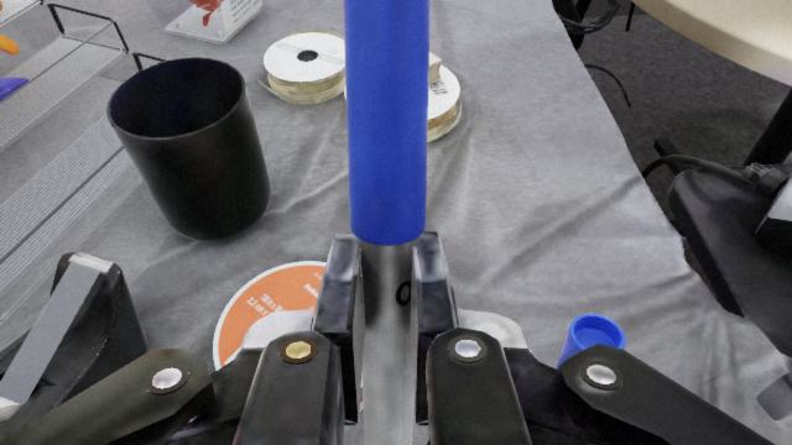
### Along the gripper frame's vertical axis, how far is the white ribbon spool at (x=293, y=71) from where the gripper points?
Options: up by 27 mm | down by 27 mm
down by 27 mm

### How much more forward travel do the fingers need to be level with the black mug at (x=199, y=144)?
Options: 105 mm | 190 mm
190 mm

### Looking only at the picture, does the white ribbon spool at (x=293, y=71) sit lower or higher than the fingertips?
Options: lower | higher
higher

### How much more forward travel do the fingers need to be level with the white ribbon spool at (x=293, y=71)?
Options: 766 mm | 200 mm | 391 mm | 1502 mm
391 mm

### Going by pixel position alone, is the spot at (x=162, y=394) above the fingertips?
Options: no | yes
no

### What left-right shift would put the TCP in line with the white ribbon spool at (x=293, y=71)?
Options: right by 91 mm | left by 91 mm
left by 91 mm

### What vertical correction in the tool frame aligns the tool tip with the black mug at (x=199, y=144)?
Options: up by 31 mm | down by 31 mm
down by 31 mm

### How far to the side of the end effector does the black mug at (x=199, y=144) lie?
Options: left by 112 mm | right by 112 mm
left by 112 mm

